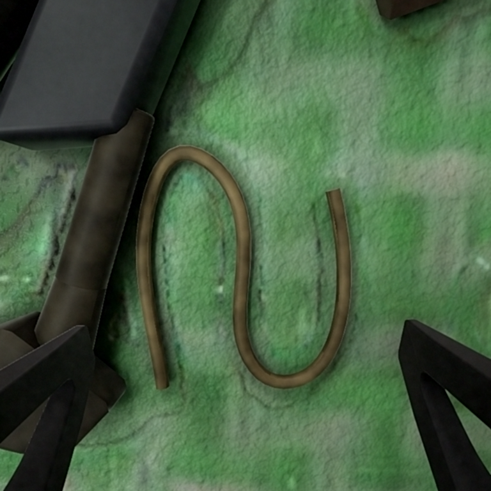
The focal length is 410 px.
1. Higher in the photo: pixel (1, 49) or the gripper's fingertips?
Pixel (1, 49).
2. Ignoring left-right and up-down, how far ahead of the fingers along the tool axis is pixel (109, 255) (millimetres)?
26
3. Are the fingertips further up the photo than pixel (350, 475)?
Yes.
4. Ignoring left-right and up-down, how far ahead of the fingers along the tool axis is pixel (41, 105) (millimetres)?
35
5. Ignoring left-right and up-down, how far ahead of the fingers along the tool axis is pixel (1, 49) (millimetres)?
47
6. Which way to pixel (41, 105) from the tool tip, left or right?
left
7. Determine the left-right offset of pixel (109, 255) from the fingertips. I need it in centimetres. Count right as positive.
-4.4
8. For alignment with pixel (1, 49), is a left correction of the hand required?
Yes.
